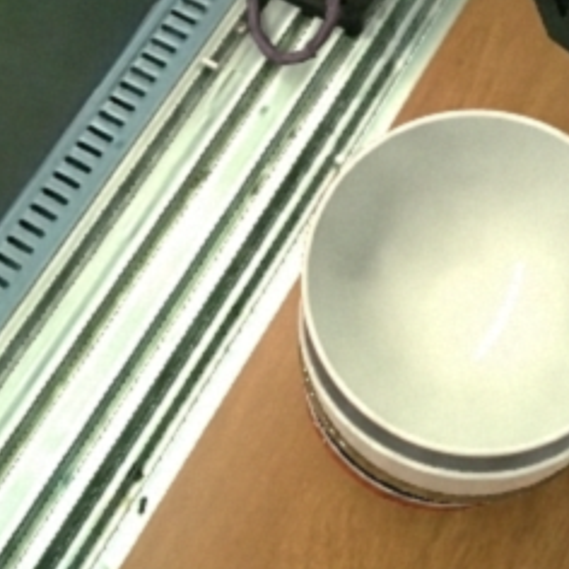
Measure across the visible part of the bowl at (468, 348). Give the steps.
Physical size ≈ 11.8 cm
Edge pixels: (478, 109), (478, 457)
Size in pixels = 457 − 109 = 348 px
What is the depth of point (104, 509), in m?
0.401
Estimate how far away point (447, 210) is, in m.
0.314
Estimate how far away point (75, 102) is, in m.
0.474
